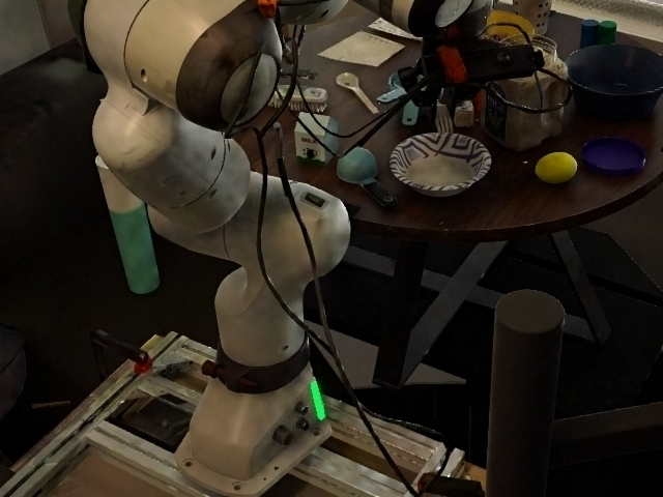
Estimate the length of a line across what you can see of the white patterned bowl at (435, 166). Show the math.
True size ≈ 14.7 cm
Opposite edges: (389, 164), (490, 164)
Size in pixels = 490 − 389 = 101 px
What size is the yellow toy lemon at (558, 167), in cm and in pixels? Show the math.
True size ≈ 5.9 cm
Opposite edges: (535, 167), (577, 167)
Size in pixels = 577 − 535 = 42 px
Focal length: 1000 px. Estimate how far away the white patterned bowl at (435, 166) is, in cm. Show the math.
Depth = focal length × true size / size in pixels = 1000 × 14.7 / 101 = 145.5 cm
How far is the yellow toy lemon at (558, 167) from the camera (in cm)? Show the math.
Depth = focal length × true size / size in pixels = 1000 × 5.9 / 42 = 140.5 cm
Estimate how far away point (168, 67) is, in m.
0.857
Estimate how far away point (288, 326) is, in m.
1.253
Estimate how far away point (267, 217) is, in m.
1.131
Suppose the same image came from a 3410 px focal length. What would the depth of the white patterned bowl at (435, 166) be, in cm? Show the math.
Depth = focal length × true size / size in pixels = 3410 × 14.7 / 101 = 496.3 cm
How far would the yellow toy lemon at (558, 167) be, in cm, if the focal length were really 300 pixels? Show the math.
Depth = focal length × true size / size in pixels = 300 × 5.9 / 42 = 42.1 cm
